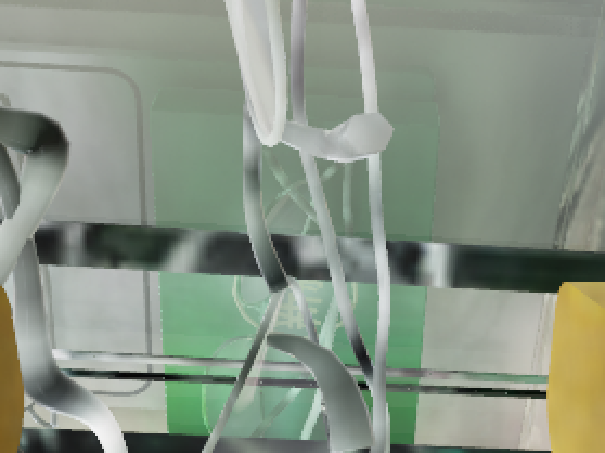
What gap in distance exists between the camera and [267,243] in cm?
11.8

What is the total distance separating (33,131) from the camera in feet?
0.393

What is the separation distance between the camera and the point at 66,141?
0.123 metres

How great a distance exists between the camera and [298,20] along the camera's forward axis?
0.350ft

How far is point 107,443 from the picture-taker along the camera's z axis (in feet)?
0.461

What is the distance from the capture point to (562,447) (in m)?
0.082

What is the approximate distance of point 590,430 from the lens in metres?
0.074

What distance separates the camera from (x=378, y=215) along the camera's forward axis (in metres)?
0.123

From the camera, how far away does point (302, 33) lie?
0.108 m

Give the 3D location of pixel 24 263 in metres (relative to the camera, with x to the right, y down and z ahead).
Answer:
(-0.033, 0.004, 0.125)
